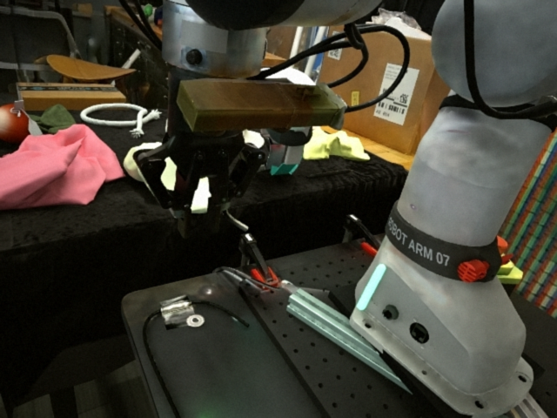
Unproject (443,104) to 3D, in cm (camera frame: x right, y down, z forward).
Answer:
(18.4, -11.6, 42.3)

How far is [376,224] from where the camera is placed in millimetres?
1002

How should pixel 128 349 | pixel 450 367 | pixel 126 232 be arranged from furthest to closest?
pixel 128 349 > pixel 126 232 > pixel 450 367

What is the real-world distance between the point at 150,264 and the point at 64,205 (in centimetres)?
16.2

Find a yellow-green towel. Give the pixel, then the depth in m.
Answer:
[347, 144], 0.969 m

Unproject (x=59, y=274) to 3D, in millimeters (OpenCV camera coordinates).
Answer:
(-318, 95, 550)

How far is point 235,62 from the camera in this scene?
0.307m

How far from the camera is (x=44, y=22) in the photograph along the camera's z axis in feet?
6.050

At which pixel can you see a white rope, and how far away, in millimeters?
[90,109], 994 millimeters

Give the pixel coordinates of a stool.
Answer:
(100,75)

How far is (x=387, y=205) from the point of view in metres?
0.991

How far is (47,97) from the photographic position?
129.8 cm

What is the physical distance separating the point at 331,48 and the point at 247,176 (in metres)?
0.156

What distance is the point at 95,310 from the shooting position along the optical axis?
61.2 cm

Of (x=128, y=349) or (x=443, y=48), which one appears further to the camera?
(x=128, y=349)

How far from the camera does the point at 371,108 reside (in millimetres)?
1169

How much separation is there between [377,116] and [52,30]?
5.562 ft

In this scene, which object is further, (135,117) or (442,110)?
(135,117)

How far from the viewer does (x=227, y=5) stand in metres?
0.186

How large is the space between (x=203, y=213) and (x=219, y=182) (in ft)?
0.882
